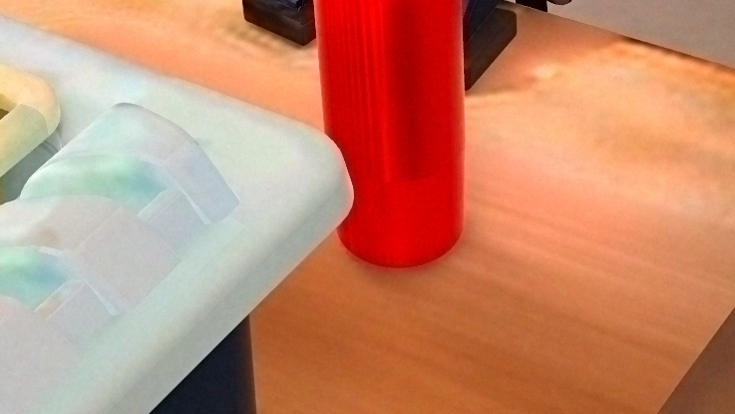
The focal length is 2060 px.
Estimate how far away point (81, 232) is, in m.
0.38
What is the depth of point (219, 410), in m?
0.41
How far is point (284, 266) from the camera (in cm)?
40.5
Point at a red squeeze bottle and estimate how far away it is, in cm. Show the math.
Pixel: (395, 13)
Edges: (321, 87), (463, 83)
Span in the image = √((463 - 321)² + (87 - 83)²) = 142 px
Actual span ≈ 3.4 cm
Distance from the camera = focal length × actual span / span in the image = 2060 × 3.4 / 142 = 49.3 cm
